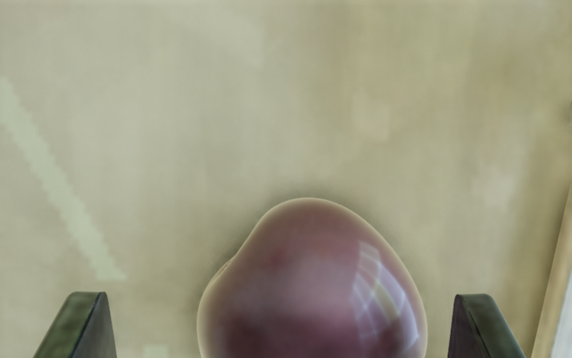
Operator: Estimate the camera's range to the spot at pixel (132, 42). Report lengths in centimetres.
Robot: 15.4 centimetres.
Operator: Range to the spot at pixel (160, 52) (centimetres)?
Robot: 15.4 centimetres.
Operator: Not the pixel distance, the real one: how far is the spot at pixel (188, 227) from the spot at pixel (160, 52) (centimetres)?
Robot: 4.7 centimetres.
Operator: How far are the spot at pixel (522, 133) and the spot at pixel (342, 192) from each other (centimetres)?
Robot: 4.8 centimetres.
